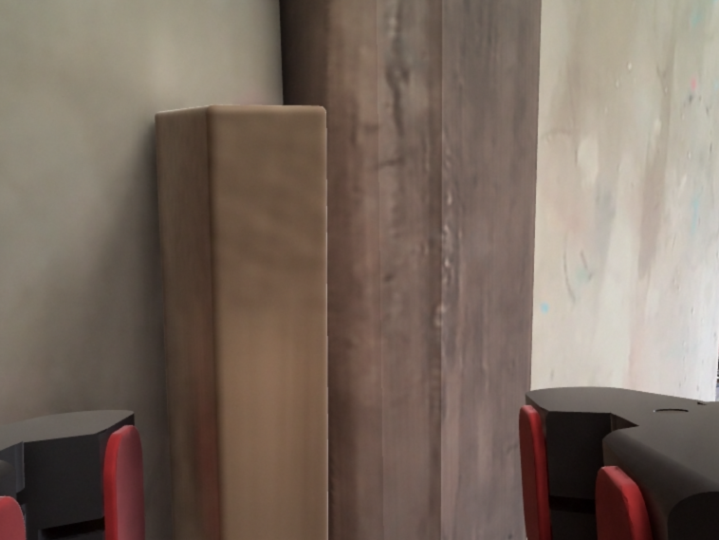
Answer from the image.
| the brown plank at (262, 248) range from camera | 16.9 cm. |
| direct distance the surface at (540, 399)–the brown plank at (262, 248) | 7.4 cm. |
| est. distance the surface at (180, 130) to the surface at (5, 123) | 5.5 cm. |
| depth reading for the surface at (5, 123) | 21.3 cm. |
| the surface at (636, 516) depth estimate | 9.7 cm. |
